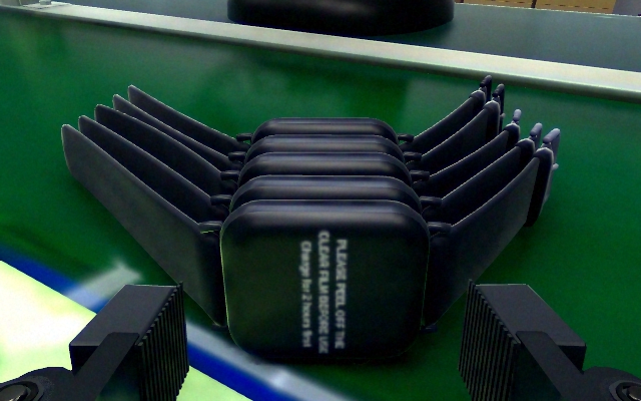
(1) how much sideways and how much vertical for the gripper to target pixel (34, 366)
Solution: left 2.4 in / down 0.8 in
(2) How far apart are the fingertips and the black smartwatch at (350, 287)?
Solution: approximately 0.6 in
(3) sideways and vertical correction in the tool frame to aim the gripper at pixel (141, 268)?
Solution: left 2.1 in / down 0.6 in
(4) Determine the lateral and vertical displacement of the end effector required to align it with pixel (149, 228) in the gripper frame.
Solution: left 1.8 in / up 0.0 in
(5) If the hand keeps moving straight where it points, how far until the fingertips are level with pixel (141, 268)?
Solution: approximately 2.1 in
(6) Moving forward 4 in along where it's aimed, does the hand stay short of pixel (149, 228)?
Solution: no
